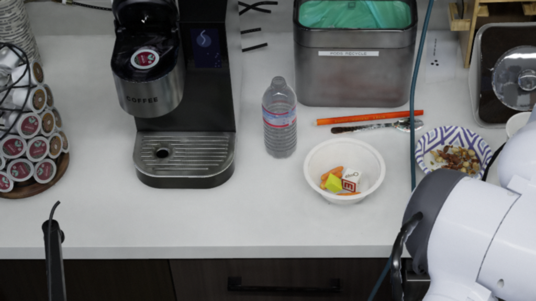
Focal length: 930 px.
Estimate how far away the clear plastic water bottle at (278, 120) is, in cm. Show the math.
Real span ≈ 6.6 cm
Edges: (262, 120), (296, 120)
Span in pixels = 296 - 262 = 34 px
Distance = focal length · real span / span in pixels = 930 · 6.6 / 34 = 180.5 cm
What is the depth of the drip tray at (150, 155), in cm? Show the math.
Real span ≈ 20.2 cm
Edges: (133, 159), (235, 160)
Span in pixels = √((235 - 133)² + (160 - 159)²) = 102 px
Distance = focal length · real span / span in pixels = 930 · 20.2 / 102 = 184.2 cm
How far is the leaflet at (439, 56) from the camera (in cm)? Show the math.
Real span ≈ 6.5 cm
Edges: (426, 56), (456, 57)
Span in pixels = √((456 - 426)² + (57 - 56)²) = 30 px
Distance = focal length · real span / span in pixels = 930 · 6.5 / 30 = 201.5 cm
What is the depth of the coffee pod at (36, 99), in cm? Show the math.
Real span ≈ 5.1 cm
Edges: (33, 111), (41, 86)
Span in pixels = √((41 - 33)² + (111 - 86)²) = 26 px
Distance = focal length · real span / span in pixels = 930 · 5.1 / 26 = 182.4 cm
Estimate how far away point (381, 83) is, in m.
1.90
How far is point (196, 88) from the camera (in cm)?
178.7
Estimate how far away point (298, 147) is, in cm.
189.2
